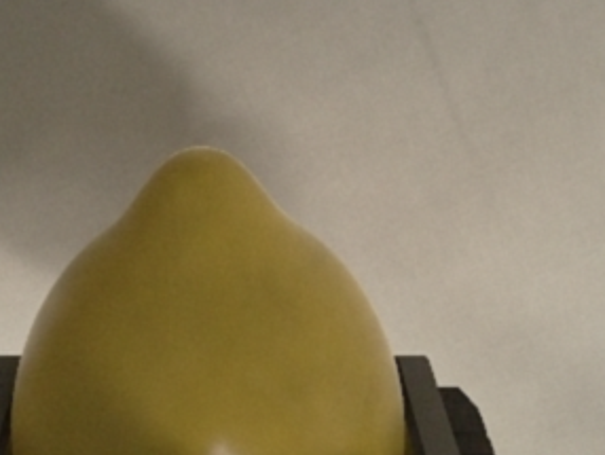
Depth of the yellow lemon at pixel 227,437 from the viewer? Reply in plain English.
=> Its depth is about 9.9 centimetres.
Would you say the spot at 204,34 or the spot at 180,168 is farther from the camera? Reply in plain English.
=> That would be the spot at 204,34.
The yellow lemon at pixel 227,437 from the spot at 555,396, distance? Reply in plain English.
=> It comes to 20.2 centimetres.
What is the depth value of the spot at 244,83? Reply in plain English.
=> I'd estimate 21.4 centimetres.
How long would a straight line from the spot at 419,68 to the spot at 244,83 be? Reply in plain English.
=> roughly 4.5 centimetres
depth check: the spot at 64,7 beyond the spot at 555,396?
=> No
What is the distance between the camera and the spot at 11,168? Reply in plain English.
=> Looks like 22.0 centimetres.
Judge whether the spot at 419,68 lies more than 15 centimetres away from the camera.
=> Yes
